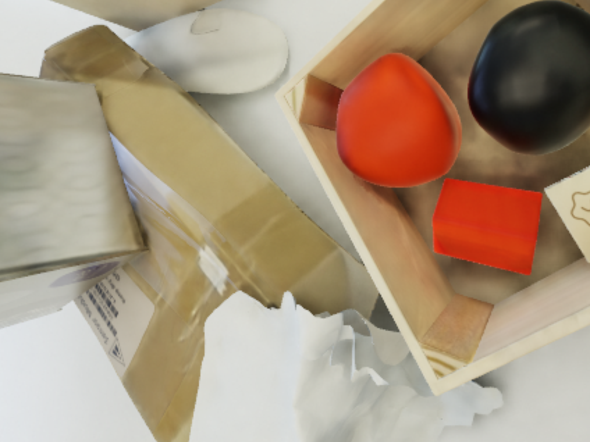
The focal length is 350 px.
Seen from the camera, the white crumpled paper located at (291, 437) lies at a depth of 0.161 metres.
Seen from the camera, the red block located at (498, 232) lies at a depth of 0.120 metres.
The estimated distance from point (355, 241) to the white crumpled paper located at (291, 437) is 0.083 metres.
From the lens, the red ball located at (416, 129) is about 0.123 metres away.
Of the dark toy located at (560, 61) and point (334, 378), the one farther from the camera is point (334, 378).
Of point (432, 166) and point (2, 406), the camera is farther from point (2, 406).
